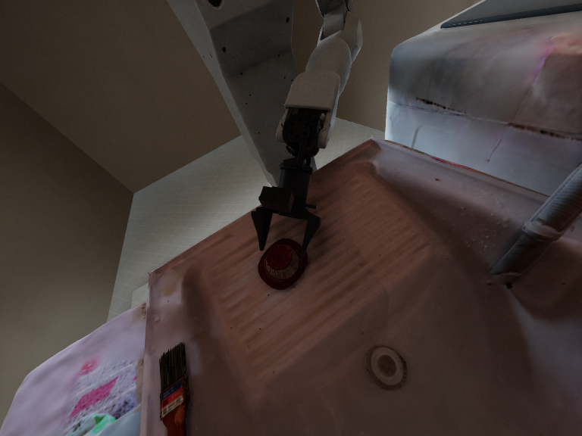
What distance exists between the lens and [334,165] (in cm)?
49.7

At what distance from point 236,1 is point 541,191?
673mm

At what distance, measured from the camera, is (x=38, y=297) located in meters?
1.188

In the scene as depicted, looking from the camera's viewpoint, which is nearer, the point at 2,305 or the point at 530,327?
the point at 530,327

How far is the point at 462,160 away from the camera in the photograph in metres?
0.471

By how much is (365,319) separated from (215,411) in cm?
28.9

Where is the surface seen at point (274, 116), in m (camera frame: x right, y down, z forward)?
(-0.045, -0.279, 0.529)

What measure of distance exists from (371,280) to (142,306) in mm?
494

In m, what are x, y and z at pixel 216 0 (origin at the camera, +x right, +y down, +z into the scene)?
(-0.144, -0.419, 0.368)

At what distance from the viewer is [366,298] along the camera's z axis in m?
0.368

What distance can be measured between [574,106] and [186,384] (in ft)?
2.304

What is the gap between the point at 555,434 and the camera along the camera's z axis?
0.788ft

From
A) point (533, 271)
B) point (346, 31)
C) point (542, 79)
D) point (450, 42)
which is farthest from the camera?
point (346, 31)

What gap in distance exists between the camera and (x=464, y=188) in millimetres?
342

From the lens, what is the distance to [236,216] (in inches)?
72.36

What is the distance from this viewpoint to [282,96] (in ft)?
1.669

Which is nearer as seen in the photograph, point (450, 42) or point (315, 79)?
point (315, 79)
